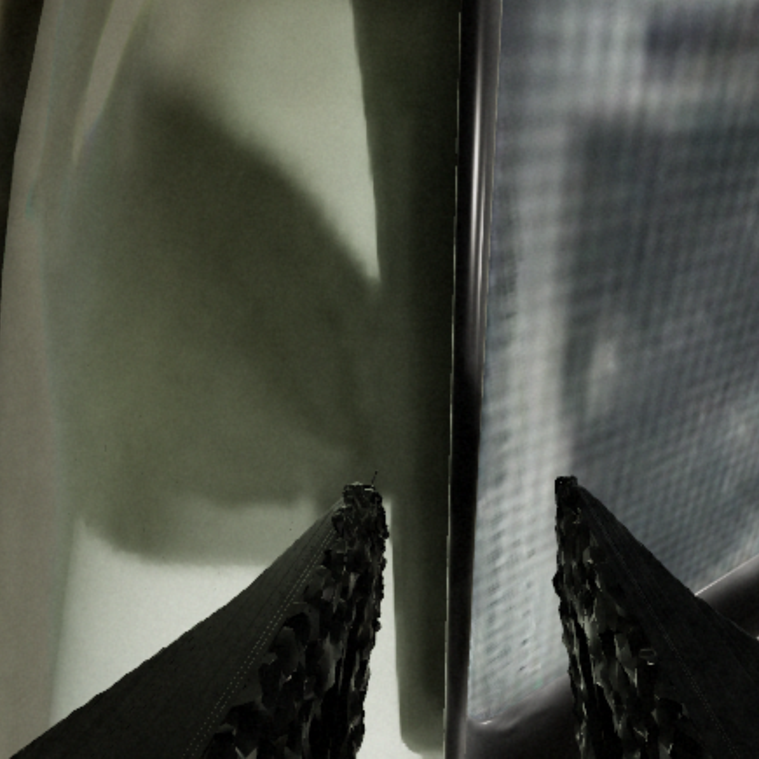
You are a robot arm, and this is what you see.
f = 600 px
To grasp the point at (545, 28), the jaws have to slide right.
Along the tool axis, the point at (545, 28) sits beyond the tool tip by 24 millimetres.
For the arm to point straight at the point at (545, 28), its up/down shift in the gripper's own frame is 72 millimetres up.
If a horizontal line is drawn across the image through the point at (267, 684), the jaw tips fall above it.
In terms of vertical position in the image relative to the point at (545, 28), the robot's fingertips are further down.
